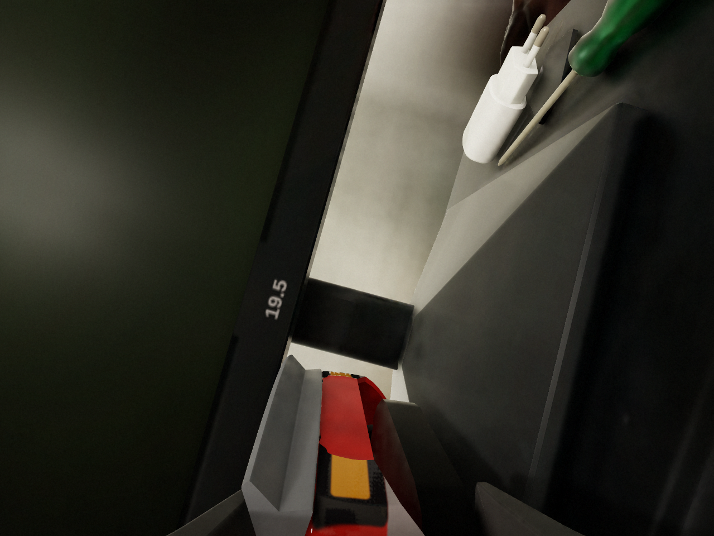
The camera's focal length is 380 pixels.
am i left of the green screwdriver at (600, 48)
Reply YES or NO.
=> YES
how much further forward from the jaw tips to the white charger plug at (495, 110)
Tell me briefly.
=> Close to 12.7 centimeters.
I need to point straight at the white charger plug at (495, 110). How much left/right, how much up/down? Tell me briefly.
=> 7.3 centimeters right and 13.6 centimeters up.
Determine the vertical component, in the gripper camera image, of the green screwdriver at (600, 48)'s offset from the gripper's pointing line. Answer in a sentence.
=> I'd say 13.5 centimeters up.
